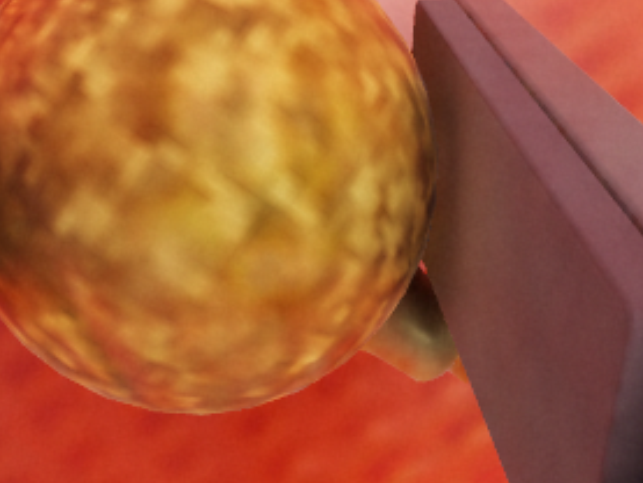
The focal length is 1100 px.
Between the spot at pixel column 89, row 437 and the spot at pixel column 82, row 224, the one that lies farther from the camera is the spot at pixel column 89, row 437.
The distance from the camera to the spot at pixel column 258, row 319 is 2.9 inches.
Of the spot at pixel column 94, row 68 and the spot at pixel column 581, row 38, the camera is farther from the spot at pixel column 581, row 38.
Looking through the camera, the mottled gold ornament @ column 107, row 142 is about 2.8 inches away.
